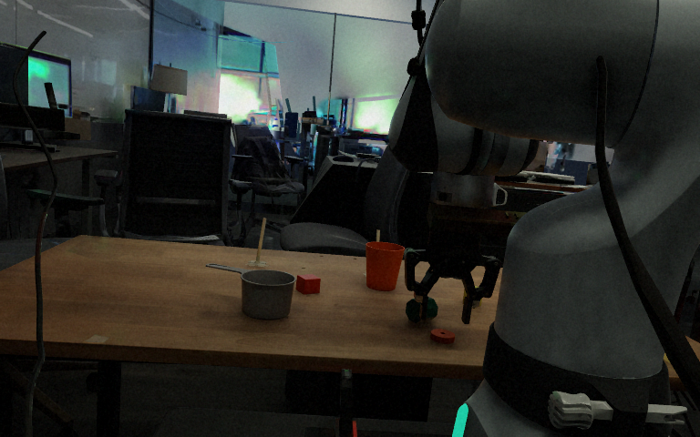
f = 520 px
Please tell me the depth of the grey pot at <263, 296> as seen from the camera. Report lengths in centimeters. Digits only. 78.5
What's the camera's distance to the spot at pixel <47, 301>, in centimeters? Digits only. 78.8
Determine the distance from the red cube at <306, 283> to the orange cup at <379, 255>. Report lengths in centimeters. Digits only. 15.1
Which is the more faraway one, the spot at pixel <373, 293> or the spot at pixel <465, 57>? spot at pixel <373, 293>
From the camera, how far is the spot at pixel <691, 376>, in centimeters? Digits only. 25.1
